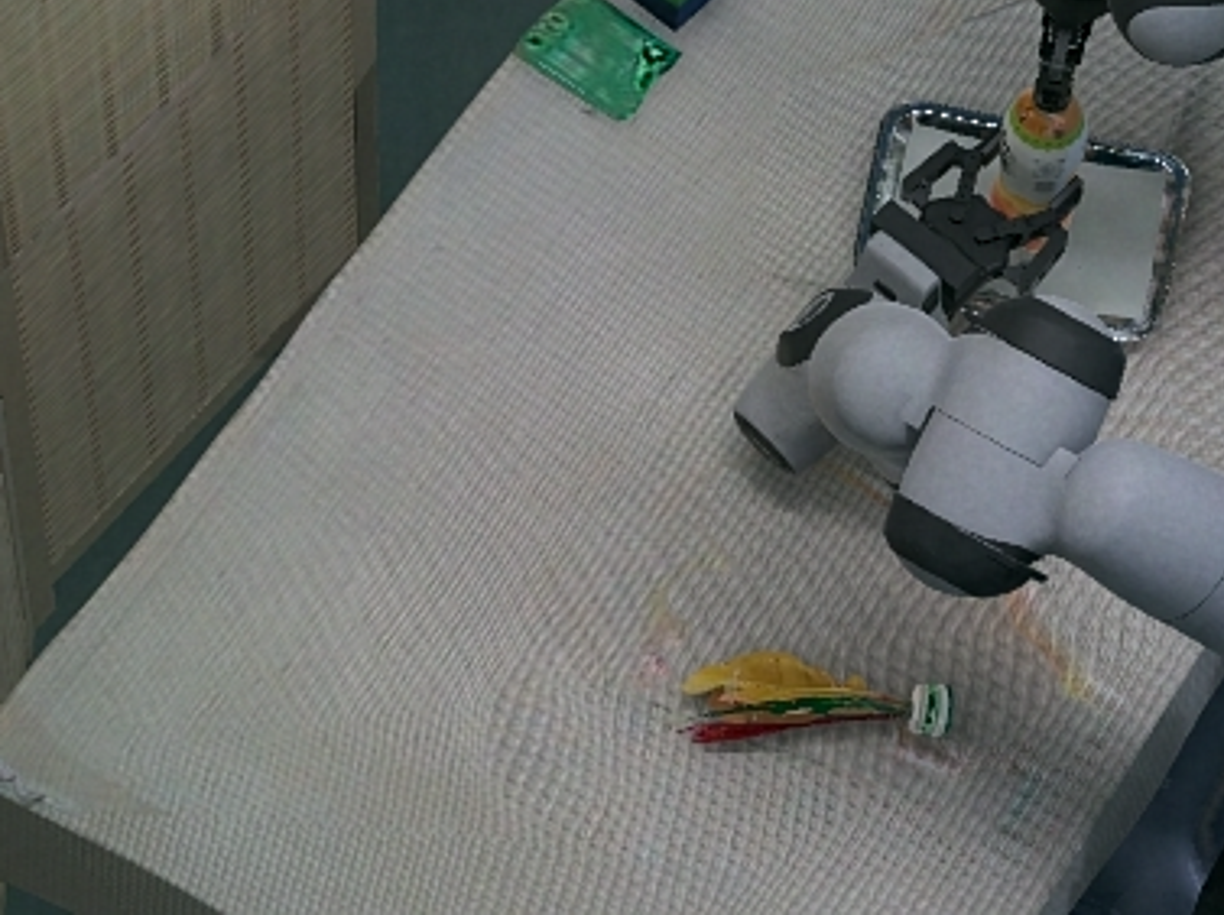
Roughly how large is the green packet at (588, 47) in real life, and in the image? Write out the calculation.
Physical size ≈ 11.3 cm
Edges: (542, 15), (649, 89)
Size in the image = sqrt((649 - 542)^2 + (89 - 15)^2) = 130 px
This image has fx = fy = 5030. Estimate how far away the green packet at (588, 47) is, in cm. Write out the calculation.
Depth = focal length * physical size / size in the image = 5030 * 11.3 / 130 = 437.2 cm
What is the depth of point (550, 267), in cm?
406.7
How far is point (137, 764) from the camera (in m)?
3.822
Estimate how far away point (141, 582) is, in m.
3.899
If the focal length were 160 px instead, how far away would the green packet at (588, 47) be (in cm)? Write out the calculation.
Depth = focal length * physical size / size in the image = 160 * 11.3 / 130 = 13.9 cm
